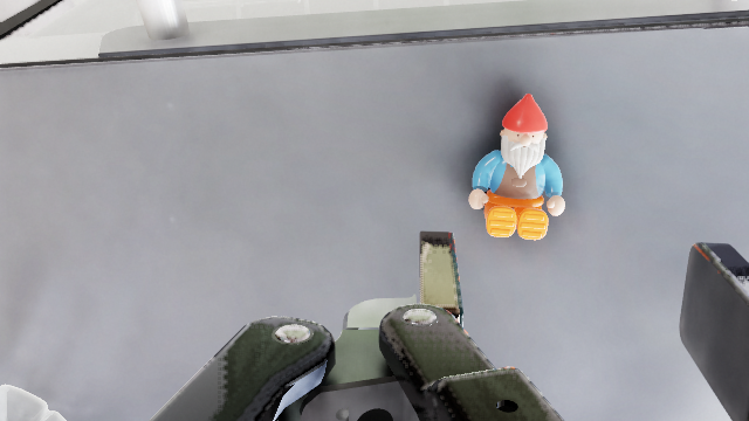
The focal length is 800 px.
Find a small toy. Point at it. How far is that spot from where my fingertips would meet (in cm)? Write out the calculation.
Where the fingertips would meet: at (563, 275), depth ~ 16.6 cm
Small toy: at (524, 165), depth ~ 20.8 cm
Forward = object depth - fingertip depth = 20.8 - 16.6 = 4.2 cm
Right of the fingertips ~ 0.0 cm
Down from the fingertips ~ -2.5 cm
Distance = sqrt(forward**2 + right**2 + down**2) = sqrt(4.2**2 + 0.0**2 + (-2.5)**2) = 4.9 cm
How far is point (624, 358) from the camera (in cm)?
23.6
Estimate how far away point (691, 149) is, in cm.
21.4
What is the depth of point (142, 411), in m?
0.253
